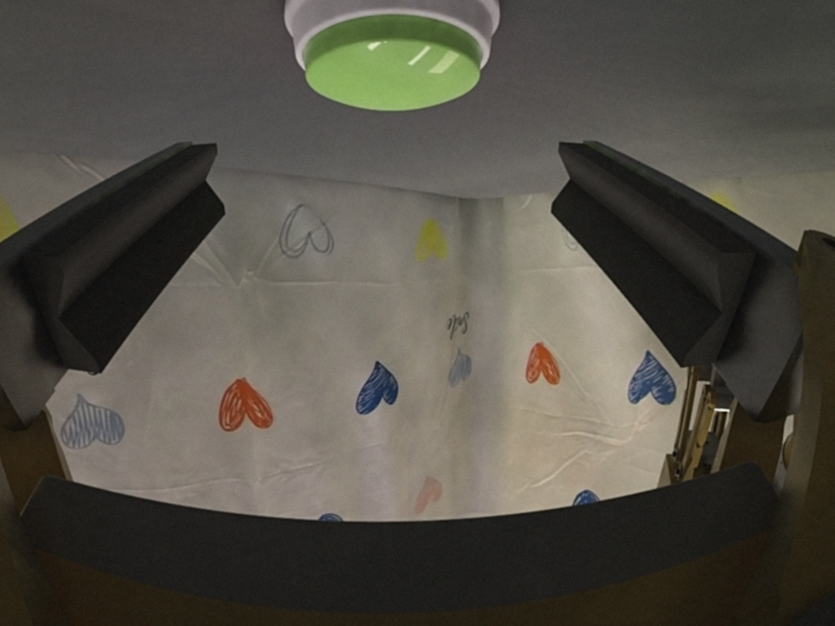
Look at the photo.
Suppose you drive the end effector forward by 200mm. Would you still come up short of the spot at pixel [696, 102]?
no
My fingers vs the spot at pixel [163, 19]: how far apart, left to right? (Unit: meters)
left by 0.095m
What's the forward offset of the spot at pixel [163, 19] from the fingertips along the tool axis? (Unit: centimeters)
5.8cm
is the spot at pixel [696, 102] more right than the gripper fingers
yes
